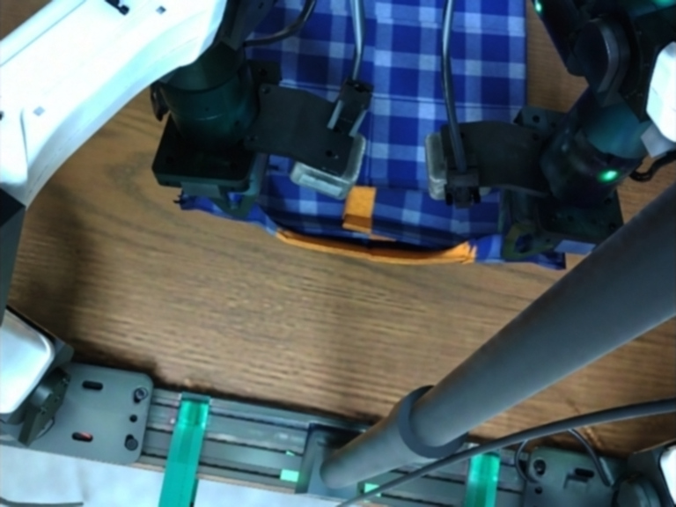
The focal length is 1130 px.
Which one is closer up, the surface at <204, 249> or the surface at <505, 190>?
the surface at <505, 190>
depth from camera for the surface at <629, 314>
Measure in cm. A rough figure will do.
around 23 centimetres
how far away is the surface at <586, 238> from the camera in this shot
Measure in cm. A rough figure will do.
around 74 centimetres
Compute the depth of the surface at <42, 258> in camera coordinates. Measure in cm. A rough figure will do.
around 92 centimetres
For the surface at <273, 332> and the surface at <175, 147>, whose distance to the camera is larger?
the surface at <273, 332>
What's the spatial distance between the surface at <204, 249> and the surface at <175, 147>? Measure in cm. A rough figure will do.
around 21 centimetres
